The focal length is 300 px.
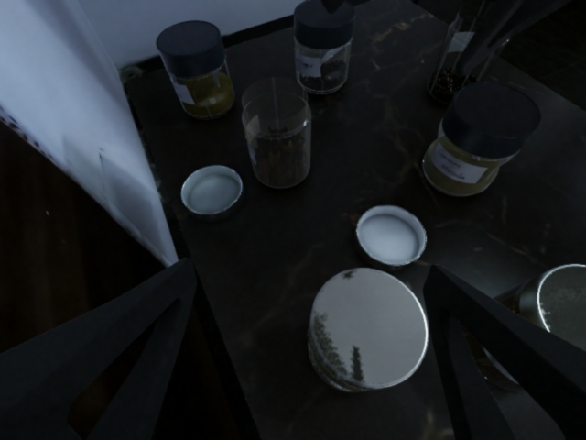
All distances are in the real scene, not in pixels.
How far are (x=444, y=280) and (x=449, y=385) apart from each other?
0.106 feet

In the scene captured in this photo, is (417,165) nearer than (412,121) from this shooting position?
Yes

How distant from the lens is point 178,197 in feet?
1.307

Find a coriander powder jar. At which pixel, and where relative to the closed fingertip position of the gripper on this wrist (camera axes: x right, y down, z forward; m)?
[211,93], offset (-0.125, -0.205, 0.322)

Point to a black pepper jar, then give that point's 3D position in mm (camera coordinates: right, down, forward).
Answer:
(333, 68), at (62, -232, 457)

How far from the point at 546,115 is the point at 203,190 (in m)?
0.515

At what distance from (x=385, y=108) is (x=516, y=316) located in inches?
17.84

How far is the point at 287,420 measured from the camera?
0.269 meters

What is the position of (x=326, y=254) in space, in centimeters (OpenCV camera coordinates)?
(3.9, 4.0, 34.9)

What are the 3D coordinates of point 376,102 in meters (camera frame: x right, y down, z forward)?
(0.134, -0.188, 0.479)

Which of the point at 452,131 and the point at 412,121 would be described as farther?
the point at 412,121

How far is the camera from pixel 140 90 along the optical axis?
51.7 cm

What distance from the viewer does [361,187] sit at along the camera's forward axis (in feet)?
1.297

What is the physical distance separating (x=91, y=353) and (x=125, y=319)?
0.012 m

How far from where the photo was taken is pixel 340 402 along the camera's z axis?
0.274 metres

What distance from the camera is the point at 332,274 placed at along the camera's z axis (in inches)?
13.23

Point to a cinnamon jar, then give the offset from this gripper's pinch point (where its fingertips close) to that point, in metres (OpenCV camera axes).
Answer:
[279, 160], offset (-0.021, -0.090, 0.236)

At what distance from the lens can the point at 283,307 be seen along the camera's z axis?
32.0 cm

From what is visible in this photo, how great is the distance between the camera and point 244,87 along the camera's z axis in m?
0.510

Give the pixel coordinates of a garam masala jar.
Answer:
[478, 173]

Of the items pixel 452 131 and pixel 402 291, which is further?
pixel 452 131
